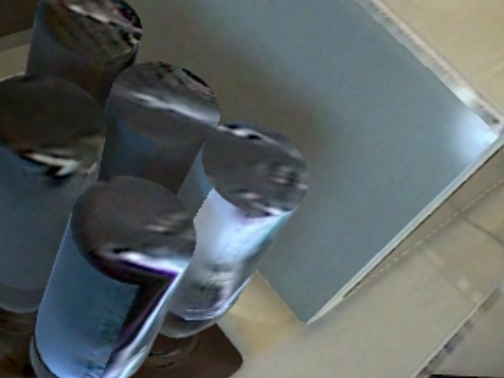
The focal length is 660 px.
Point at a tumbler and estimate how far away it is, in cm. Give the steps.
Position in the image: (81, 306)
Edge pixels: (54, 263), (171, 302)
Span in the image = √((171 - 54)² + (302 - 263)²) = 123 px
Real span ≈ 5.8 cm
Distance = focal length · real span / span in the image = 660 · 5.8 / 123 = 31.1 cm
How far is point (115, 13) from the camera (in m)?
0.365
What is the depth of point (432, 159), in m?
0.361
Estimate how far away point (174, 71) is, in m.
0.351
